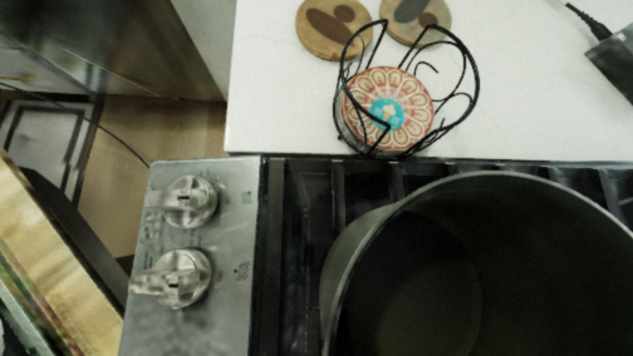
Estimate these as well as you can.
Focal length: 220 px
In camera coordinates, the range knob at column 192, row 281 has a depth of 187 millimetres.
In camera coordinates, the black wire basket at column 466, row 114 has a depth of 180 millimetres.
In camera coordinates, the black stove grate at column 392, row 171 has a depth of 221 millimetres.
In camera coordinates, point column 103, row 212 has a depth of 1039 millimetres.
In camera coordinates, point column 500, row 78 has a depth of 295 millimetres.
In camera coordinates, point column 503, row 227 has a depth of 154 millimetres.
